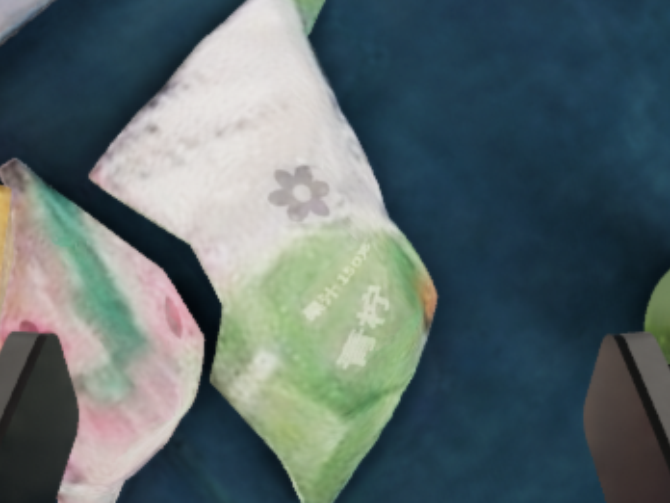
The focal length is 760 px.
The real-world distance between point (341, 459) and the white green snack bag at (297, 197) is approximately four inches.
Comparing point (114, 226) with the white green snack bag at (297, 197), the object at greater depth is point (114, 226).
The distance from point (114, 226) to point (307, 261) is four inches.
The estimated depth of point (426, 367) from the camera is eleven inches.
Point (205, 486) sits eleven inches from the camera.
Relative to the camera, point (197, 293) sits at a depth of eleven inches.
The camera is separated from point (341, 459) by ten inches.
